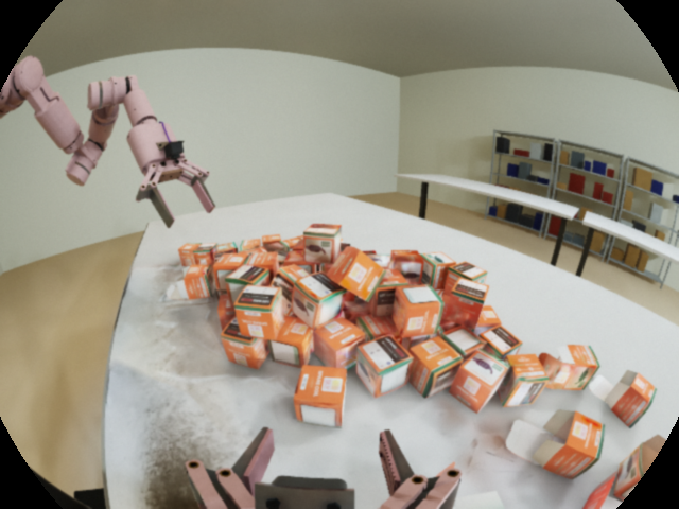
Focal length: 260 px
Prompt: Depth estimate for the open orange box at pixel (598, 388), please. Round it. Write numbers in words.
Response: Twenty-one centimetres.

Prompt: The spot at pixel (318, 392) is it farther from camera than the spot at pixel (438, 338)? Yes or no?
Response: No.

Prompt: What is the depth value of the spot at pixel (283, 323)? Round it. Write numbers in words.
Response: Thirty-three centimetres.

Prompt: If I drew a straight line from the open orange box at pixel (598, 388) to the spot at pixel (318, 392), how long would it be? Round it. Write numbers in words.
Response: Forty-two centimetres.

Prompt: What is the distance between the camera and the spot at pixel (300, 346)? Round it. Write numbers in words.
Response: Thirty centimetres.

Prompt: I need to know: is the spot at pixel (247, 247) over 76 centimetres from the camera? Yes or no?
Response: No.

Prompt: At what distance from the camera does the spot at pixel (458, 358) appear? Round it. Write numbers in words.
Response: Twenty-seven centimetres.

Prompt: Depth estimate for the spot at pixel (427, 486), please. Round it. Write numbers in words.
Response: Eight centimetres.

